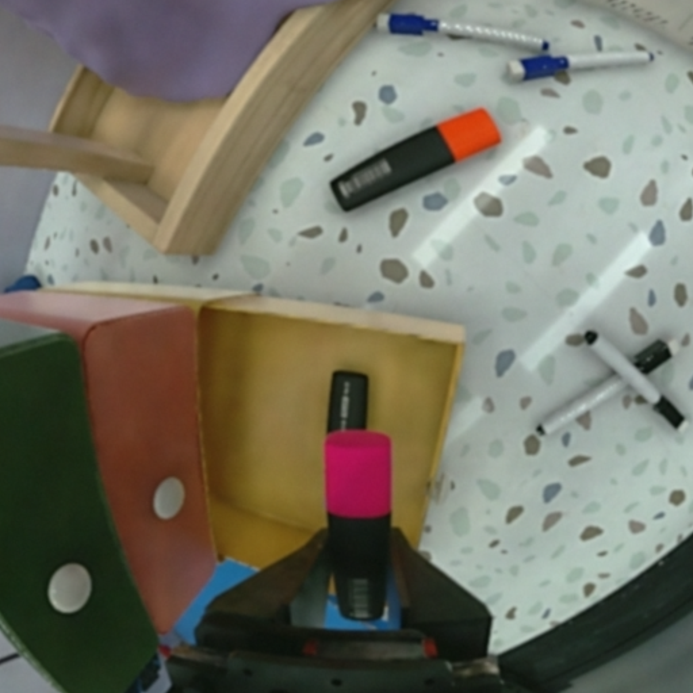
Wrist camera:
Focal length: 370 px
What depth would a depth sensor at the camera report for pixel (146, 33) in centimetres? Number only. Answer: 16.6
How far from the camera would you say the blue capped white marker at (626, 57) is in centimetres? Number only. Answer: 14.1
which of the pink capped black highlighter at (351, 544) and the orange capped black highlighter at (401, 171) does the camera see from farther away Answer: orange capped black highlighter
